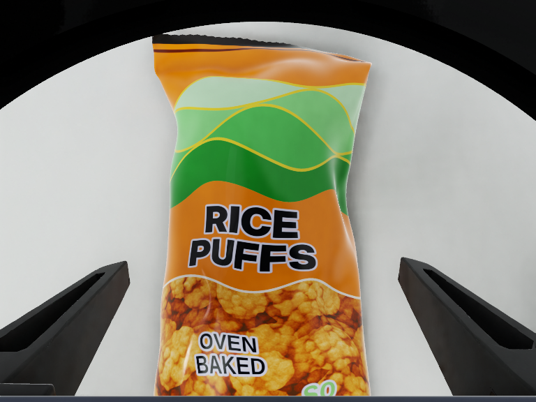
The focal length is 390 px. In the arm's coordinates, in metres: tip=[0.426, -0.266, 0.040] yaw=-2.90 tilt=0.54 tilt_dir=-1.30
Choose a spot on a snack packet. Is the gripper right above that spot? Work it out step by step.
Snack packet: at (285, 223)
Going straight down, the gripper lands at: (267, 276)
Gap right in the image ≈ 0.007 m
Gap up in the image ≈ 0.020 m
Image right, in the arm's axes = (cos(yaw), sin(yaw)) = (cos(-2.90), sin(-2.90)) = (-0.971, -0.239)
Image up, in the arm's axes = (-sin(yaw), cos(yaw)) = (0.239, -0.971)
Move = gap right × image right + gap up × image up = 0.007 × (-0.971, -0.239) + 0.020 × (0.239, -0.971) = (-0.002, -0.021) m
Target = tip + move = (0.426, -0.266) + (-0.002, -0.021) = (0.424, -0.287) m
Distance to move = √((-0.002)² + (-0.021)²) = 0.021 m
Lined up (within 0.02 m)? 0.021 ≥ 0.02, so no
